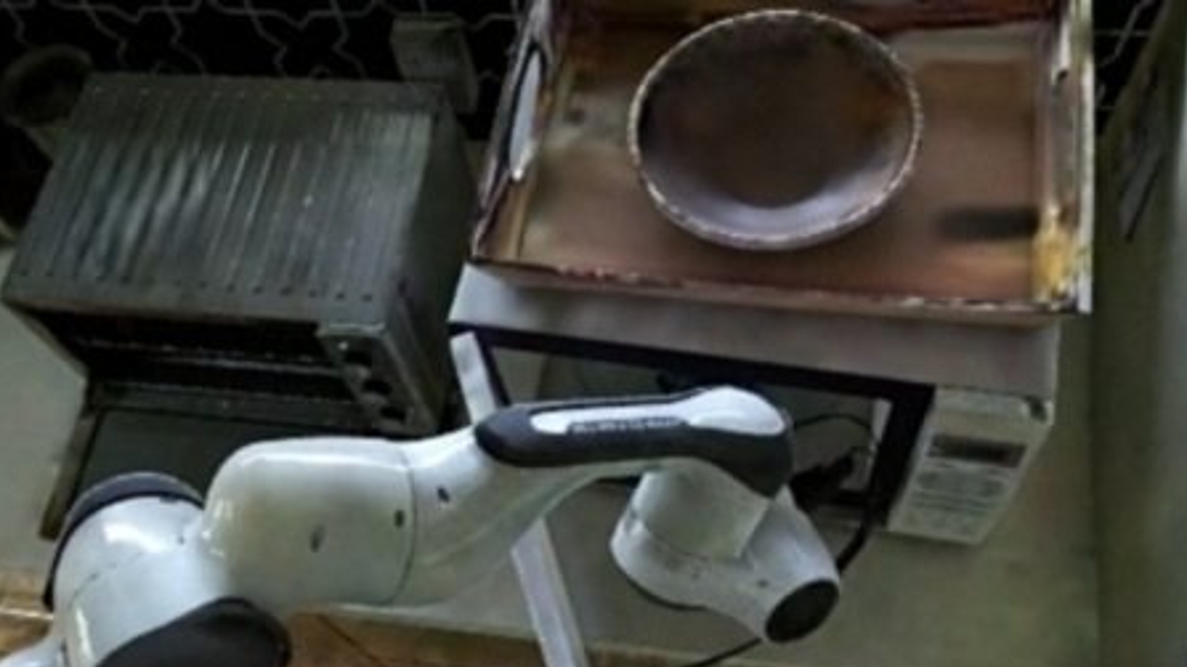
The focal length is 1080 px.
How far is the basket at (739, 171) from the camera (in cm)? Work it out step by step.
Actual size ~ 25.1 cm
Edge pixels: (626, 130), (923, 130)
Size in pixels = 923 - 626 = 297 px
Distance = focal length * actual size / size in pixels = 1080 * 25.1 / 297 = 91.3 cm
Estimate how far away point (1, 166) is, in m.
1.38
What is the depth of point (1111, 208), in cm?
119.6
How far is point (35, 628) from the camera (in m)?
1.62
